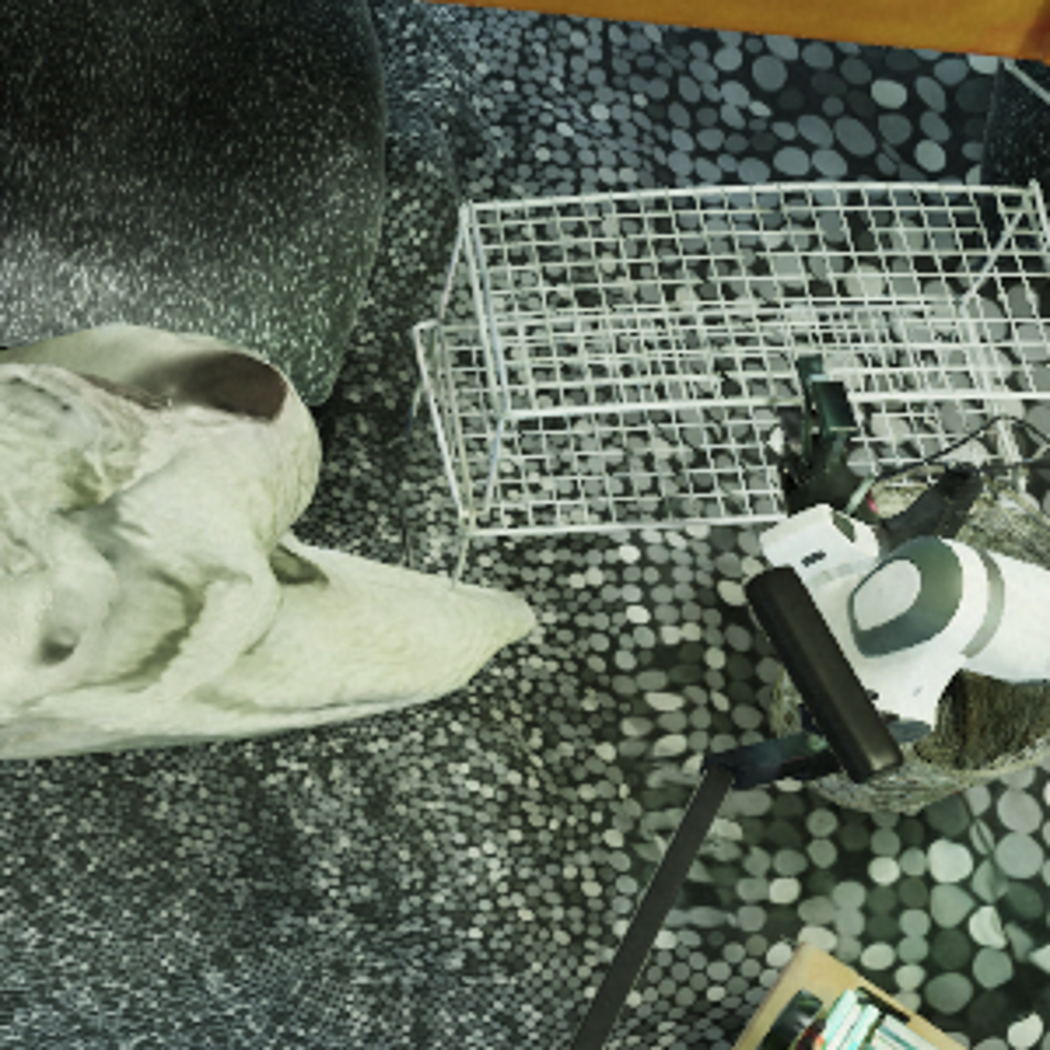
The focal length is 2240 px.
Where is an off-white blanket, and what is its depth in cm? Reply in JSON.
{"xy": [92, 463], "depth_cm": 202.7}
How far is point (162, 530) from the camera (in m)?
2.020
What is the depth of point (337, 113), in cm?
234.3
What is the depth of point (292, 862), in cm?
213.4
